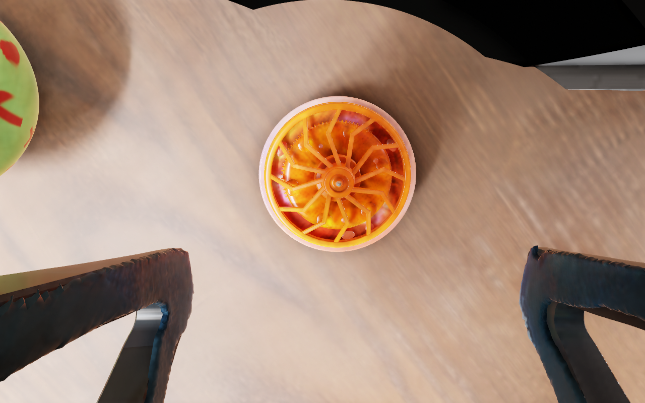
Measure the width of the round orange toy at pixel (312,173) from the image. Answer: 2.0in
Give the depth of the round orange toy at pixel (312,173) relative to the camera. Answer: 6.0in
